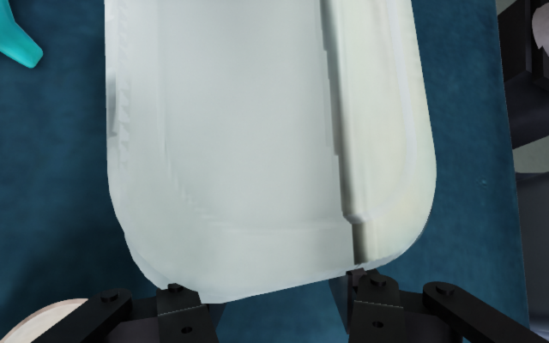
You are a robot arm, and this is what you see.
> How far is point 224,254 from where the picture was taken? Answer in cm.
Roughly 10.3 cm.
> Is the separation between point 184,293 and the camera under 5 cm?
No.
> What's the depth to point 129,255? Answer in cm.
Roughly 23.6 cm.
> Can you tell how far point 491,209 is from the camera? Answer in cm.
Roughly 34.8 cm.
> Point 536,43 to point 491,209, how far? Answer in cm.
Roughly 25.5 cm.
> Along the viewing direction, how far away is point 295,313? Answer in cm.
Roughly 25.8 cm.
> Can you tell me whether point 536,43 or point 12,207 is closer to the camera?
Point 12,207.
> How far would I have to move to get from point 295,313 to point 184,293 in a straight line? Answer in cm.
Roughly 17.3 cm.
